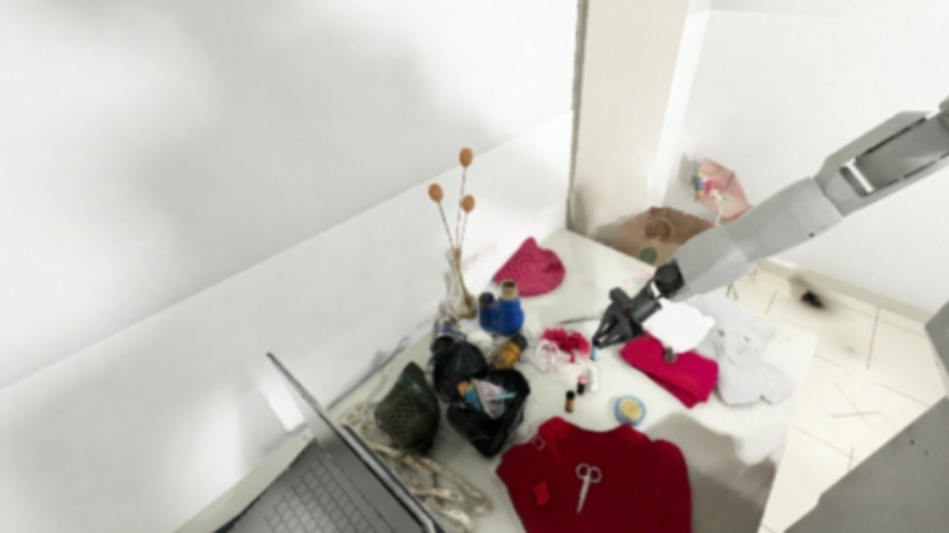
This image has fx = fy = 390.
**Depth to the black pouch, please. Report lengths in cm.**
Roughly 80.4 cm.

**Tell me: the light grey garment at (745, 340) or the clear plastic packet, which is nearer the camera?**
The clear plastic packet.

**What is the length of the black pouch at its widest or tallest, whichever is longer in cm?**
Roughly 23.1 cm.

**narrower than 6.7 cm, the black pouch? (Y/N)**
N.

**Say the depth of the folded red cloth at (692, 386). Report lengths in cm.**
Roughly 84.7 cm.

